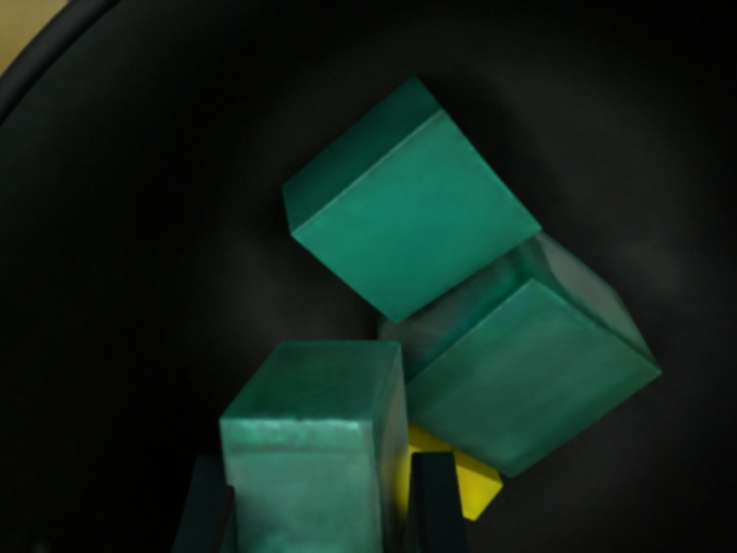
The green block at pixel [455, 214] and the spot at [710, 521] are 10 cm apart.
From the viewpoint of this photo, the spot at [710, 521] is 15 cm away.
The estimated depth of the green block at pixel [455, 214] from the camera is 12 cm.
